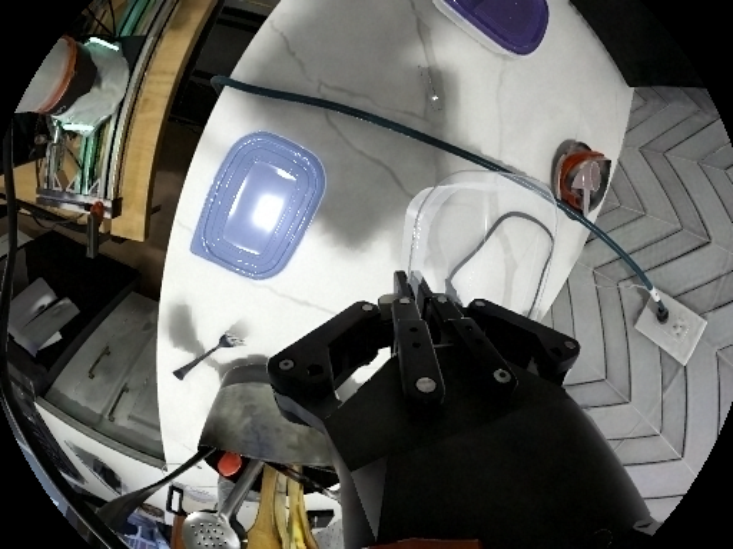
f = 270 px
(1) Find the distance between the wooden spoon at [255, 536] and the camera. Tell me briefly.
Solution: Depth: 0.197 m.
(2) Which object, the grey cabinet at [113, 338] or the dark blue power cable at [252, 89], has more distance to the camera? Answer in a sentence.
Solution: It would be the grey cabinet.
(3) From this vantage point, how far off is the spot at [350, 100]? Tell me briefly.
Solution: 0.242 m, roughly.
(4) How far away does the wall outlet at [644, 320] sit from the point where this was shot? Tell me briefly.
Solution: Roughly 0.257 m from the viewpoint.
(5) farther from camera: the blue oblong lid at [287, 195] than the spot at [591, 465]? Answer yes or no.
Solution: yes
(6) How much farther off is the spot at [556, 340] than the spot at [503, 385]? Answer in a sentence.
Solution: The gap is 0.022 m.
